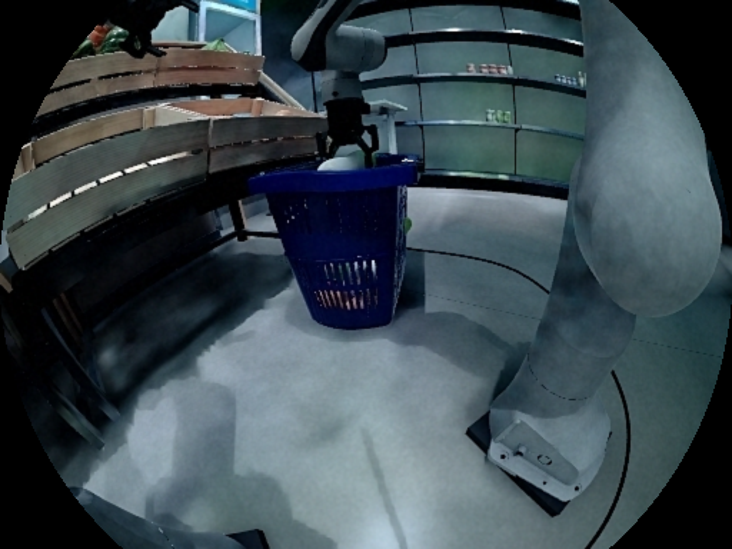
viewer distance to the blue basket @ (373, 232): 41.9 centimeters
closest between the spot at (289, 283) and the spot at (278, 310): the spot at (278, 310)
distance from camera to the wooden crate @ (162, 73): 39.4 centimeters
the spot at (386, 206) depth from viewpoint: 39.8 centimeters
camera range to the spot at (336, 40): 28.5 centimeters
